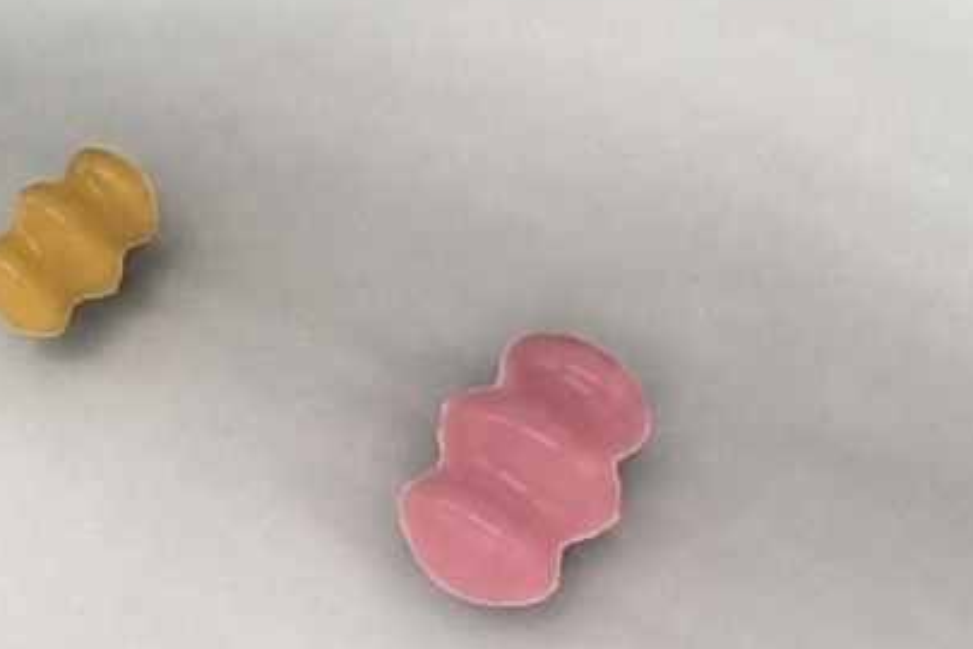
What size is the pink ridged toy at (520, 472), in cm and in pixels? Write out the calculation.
Physical size ≈ 3.5 cm
Opposite edges: (429, 574), (619, 363)
Apparent size = √((619 − 429)² + (574 − 363)²) = 284 px
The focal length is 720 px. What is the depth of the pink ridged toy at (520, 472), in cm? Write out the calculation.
Depth = focal length × physical size ÷ apparent size = 720 × 3.5 ÷ 284 = 8.9 cm
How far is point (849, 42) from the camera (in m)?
0.16
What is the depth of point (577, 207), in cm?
13.3
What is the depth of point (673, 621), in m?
0.10
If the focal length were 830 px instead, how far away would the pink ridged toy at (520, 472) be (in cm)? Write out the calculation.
Depth = focal length × physical size ÷ apparent size = 830 × 3.5 ÷ 284 = 10.2 cm
